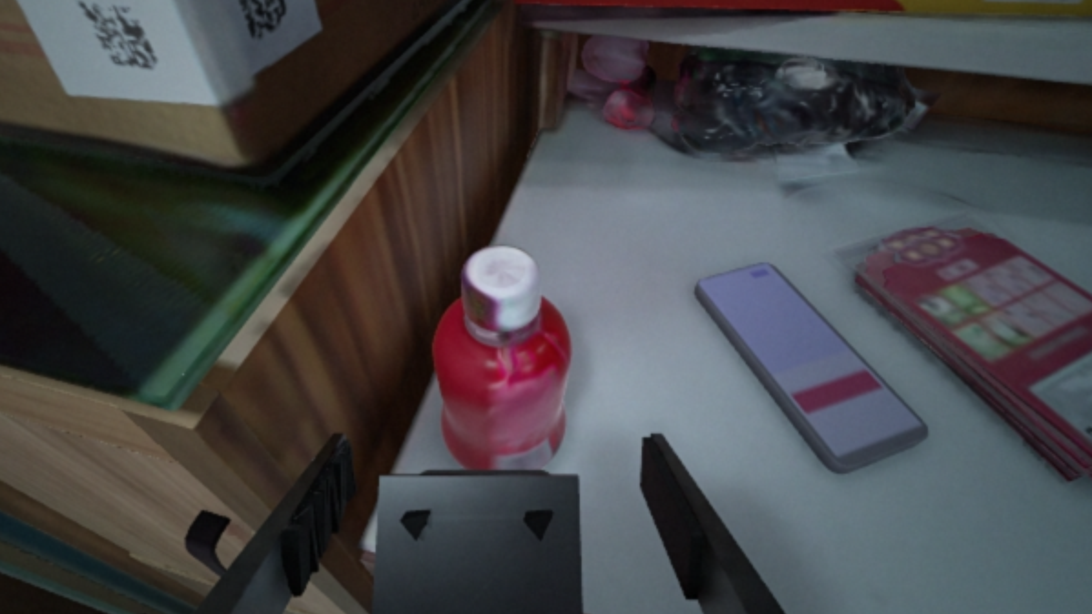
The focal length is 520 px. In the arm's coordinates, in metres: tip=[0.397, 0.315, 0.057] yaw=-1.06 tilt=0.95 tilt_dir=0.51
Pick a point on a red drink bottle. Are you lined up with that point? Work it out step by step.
Red drink bottle: pixel (511, 368)
Where the gripper would land if lowered straight down: (502, 568)
Gap right in the picture ≈ 0.005 m
Gap up in the picture ≈ 0.056 m
Picture right, in the arm's axes = (cos(yaw), sin(yaw)) = (cos(-1.06), sin(-1.06)) = (0.489, -0.872)
Picture up, in the arm's axes = (-sin(yaw), cos(yaw)) = (0.872, 0.489)
Move = gap right × picture right + gap up × picture up = 0.005 × (0.489, -0.872) + 0.056 × (0.872, 0.489) = (0.051, 0.023) m
New position = tip + move = (0.397, 0.315) + (0.051, 0.023) = (0.448, 0.338) m
Length of the move = √(0.051² + 0.023²) = 0.056 m
Lined up (within 0.02 m)? 0.056 ≥ 0.02, so no
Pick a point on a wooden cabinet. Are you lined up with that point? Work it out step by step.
Wooden cabinet: pixel (192, 518)
Where the gripper would land if lowered straight down: (502, 568)
Gap right in the picture ≈ -0.180 m
Gap up in the picture ≈ 0.030 m
Picture right, in the arm's axes = (cos(yaw), sin(yaw)) = (cos(-1.06), sin(-1.06)) = (0.489, -0.872)
Picture up, in the arm's axes = (-sin(yaw), cos(yaw)) = (0.872, 0.489)
Move = gap right × picture right + gap up × picture up = -0.180 × (0.489, -0.872) + 0.030 × (0.872, 0.489) = (-0.062, 0.172) m
New position = tip + move = (0.397, 0.315) + (-0.062, 0.172) = (0.335, 0.487) m
Length of the move = √((-0.062)² + 0.172²) = 0.183 m
Lined up (within 0.02 m)? 0.183 ≥ 0.02, so no
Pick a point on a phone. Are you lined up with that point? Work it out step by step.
Phone: pixel (830, 374)
Where the gripper would land if lowered straight down: (502, 568)
Gap right in the picture ≈ 0.215 m
Gap up in the picture ≈ 0.110 m
Picture right, in the arm's axes = (cos(yaw), sin(yaw)) = (cos(-1.06), sin(-1.06)) = (0.489, -0.872)
Picture up, in the arm's axes = (-sin(yaw), cos(yaw)) = (0.872, 0.489)
Move = gap right × picture right + gap up × picture up = 0.215 × (0.489, -0.872) + 0.110 × (0.872, 0.489) = (0.201, -0.134) m
New position = tip + move = (0.397, 0.315) + (0.201, -0.134) = (0.598, 0.181) m
Length of the move = √(0.201² + (-0.134)²) = 0.242 m
Lined up (within 0.02 m)? 0.242 ≥ 0.02, so no
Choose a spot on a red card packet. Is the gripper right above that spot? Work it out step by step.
Red card packet: pixel (999, 292)
Where the gripper would land if lowered straight down: (502, 568)
Gap right in the picture ≈ 0.365 m
Gap up in the picture ≈ 0.175 m
Picture right, in the arm's axes = (cos(yaw), sin(yaw)) = (cos(-1.06), sin(-1.06)) = (0.489, -0.872)
Picture up, in the arm's axes = (-sin(yaw), cos(yaw)) = (0.872, 0.489)
Move = gap right × picture right + gap up × picture up = 0.365 × (0.489, -0.872) + 0.175 × (0.872, 0.489) = (0.331, -0.233) m
New position = tip + move = (0.397, 0.315) + (0.331, -0.233) = (0.728, 0.082) m
Length of the move = √(0.331² + (-0.233)²) = 0.405 m
Lined up (within 0.02 m)? 0.405 ≥ 0.02, so no
